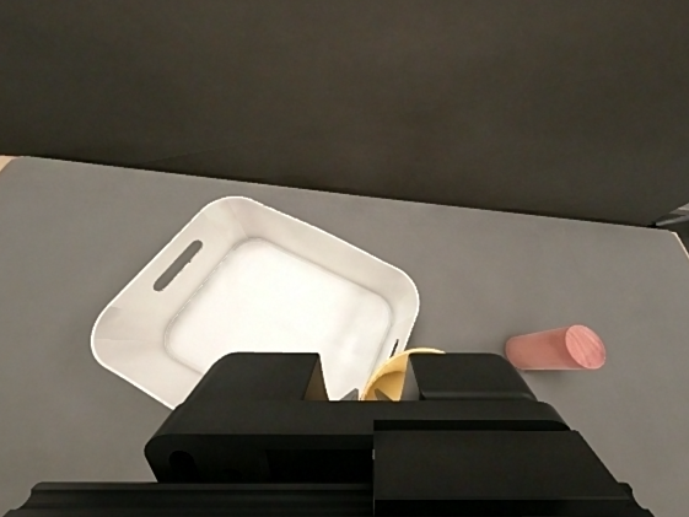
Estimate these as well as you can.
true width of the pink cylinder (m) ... 0.05
